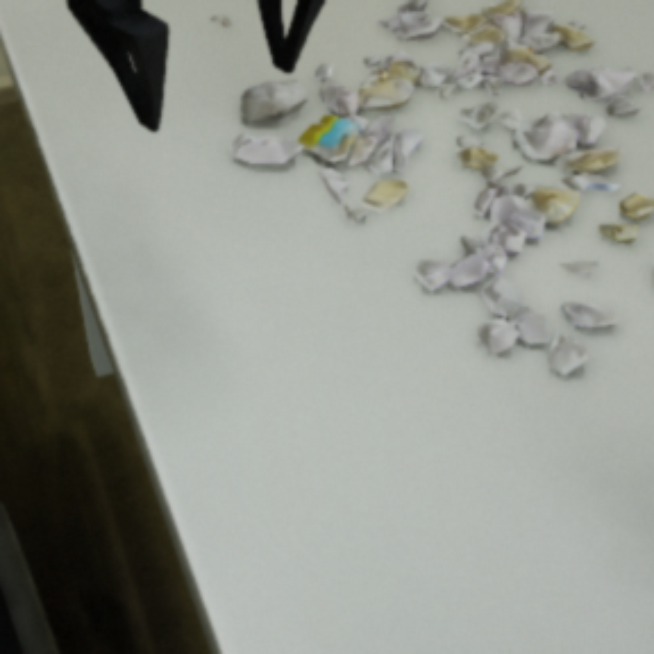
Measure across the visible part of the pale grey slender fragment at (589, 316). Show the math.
True span ≈ 3.2 cm
Opposite edges: (563, 313), (619, 321)
Span in the image = √((619 - 563)² + (321 - 313)²) = 57 px
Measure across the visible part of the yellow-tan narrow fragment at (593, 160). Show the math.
True span ≈ 4.0 cm
Opposite edges: (561, 166), (622, 156)
Span in the image = √((622 - 561)² + (166 - 156)²) = 62 px
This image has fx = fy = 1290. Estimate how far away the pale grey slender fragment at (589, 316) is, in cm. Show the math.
Distance = focal length · true span / span in the image = 1290 · 3.2 / 57 = 72.4 cm
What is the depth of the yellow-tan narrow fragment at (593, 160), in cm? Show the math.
Distance = focal length · true span / span in the image = 1290 · 4.0 / 62 = 83.2 cm
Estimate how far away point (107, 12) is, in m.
0.632
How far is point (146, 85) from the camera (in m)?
0.657
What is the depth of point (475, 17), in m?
1.047
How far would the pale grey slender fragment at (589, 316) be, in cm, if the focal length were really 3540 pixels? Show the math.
Distance = focal length · true span / span in the image = 3540 · 3.2 / 57 = 198.7 cm
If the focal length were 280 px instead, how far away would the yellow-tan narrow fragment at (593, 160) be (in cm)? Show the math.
Distance = focal length · true span / span in the image = 280 · 4.0 / 62 = 18.1 cm
